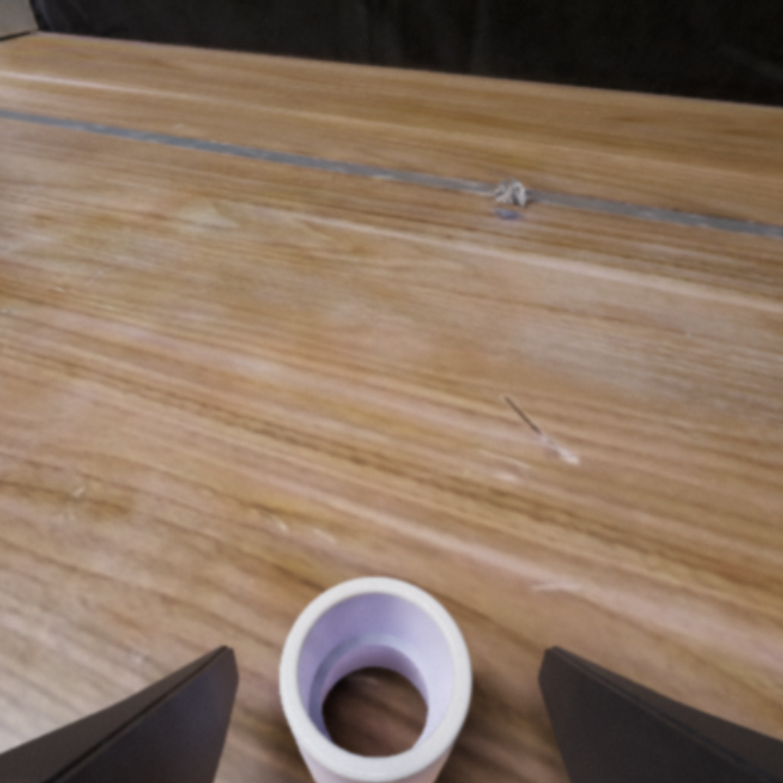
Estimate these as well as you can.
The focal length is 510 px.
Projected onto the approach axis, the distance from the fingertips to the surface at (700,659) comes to 0.012 m.
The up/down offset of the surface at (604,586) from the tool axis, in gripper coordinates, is 0.012 m down.
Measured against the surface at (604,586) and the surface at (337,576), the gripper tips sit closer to the surface at (337,576).
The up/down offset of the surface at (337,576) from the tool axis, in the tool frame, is 0.011 m down.
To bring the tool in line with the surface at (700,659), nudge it right.
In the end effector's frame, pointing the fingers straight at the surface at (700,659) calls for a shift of 0.081 m right and 0.017 m down.
